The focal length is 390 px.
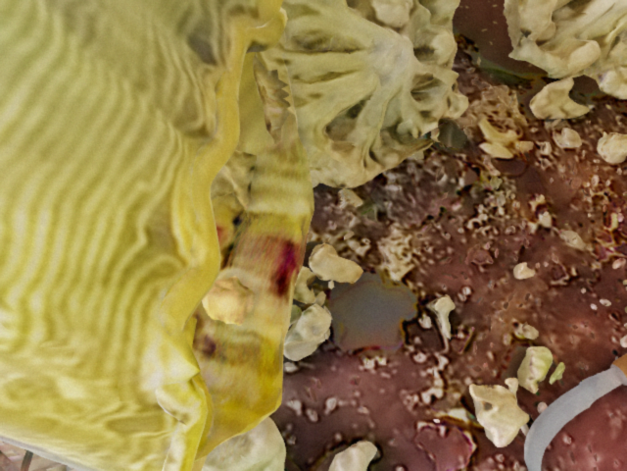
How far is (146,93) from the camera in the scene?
0.489ft

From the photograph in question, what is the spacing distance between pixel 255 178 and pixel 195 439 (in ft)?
0.67

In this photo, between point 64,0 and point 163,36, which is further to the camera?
point 163,36

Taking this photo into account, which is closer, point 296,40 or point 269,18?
point 269,18

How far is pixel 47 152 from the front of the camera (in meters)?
0.12

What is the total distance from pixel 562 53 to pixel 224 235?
326 mm

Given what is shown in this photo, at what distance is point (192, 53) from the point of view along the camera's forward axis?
0.601ft

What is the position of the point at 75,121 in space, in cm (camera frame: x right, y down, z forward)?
(-7.2, -3.5, 11.7)

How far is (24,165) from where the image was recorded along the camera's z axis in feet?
0.36

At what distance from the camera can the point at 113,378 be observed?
12.5 cm

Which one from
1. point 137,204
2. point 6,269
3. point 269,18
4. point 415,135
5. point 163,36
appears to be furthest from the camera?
point 415,135

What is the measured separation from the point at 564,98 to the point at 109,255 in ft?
1.27

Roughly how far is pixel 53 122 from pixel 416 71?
0.817 feet

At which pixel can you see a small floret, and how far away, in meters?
[537, 372], 0.256 meters

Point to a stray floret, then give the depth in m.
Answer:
[553, 97], 0.348 m

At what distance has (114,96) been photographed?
12.9 cm

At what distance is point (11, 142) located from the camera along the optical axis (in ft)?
0.36

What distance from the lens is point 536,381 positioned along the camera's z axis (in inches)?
10.37

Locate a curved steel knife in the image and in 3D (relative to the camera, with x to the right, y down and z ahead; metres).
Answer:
[550, 429], at (0.159, 0.130, 0.258)

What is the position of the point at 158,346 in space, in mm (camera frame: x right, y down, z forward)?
(-51, 37, 128)
